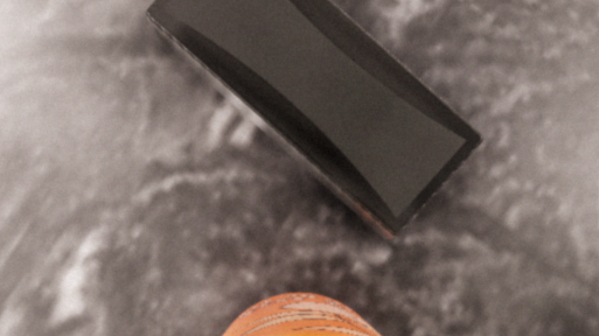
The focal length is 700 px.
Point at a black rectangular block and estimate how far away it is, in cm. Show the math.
Location: (398, 141)
Endpoints: (264, 131), (358, 25)
Apparent size = √((358 − 264)² + (131 − 25)²) = 142 px
Real size ≈ 4.9 cm
Depth = focal length × real size / apparent size = 700 × 4.9 / 142 = 24.2 cm
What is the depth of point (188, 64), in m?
0.265
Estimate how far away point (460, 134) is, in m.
0.239
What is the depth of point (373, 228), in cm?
26.3
